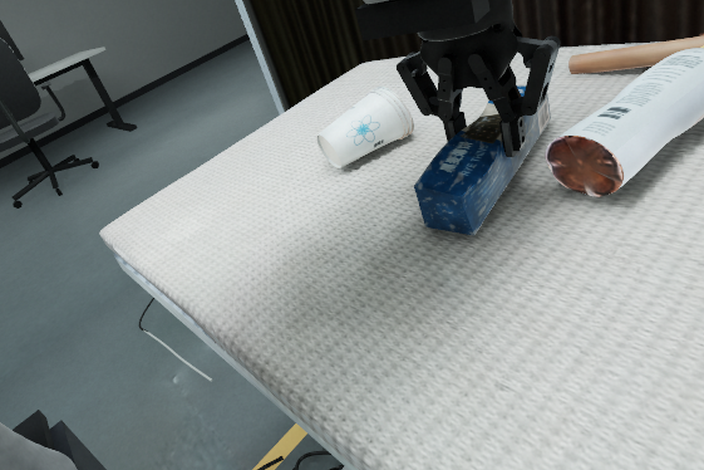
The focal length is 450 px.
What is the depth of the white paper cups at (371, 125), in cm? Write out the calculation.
Real size: about 11.8 cm
Edges: (325, 156), (405, 103)
Size in pixels = sqrt((405 - 325)^2 + (156 - 103)^2) = 96 px
Depth = focal length * real size / size in pixels = 450 * 11.8 / 96 = 55.3 cm
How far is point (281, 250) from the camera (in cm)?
45.5
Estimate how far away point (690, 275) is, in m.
0.28
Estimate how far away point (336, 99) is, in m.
0.78
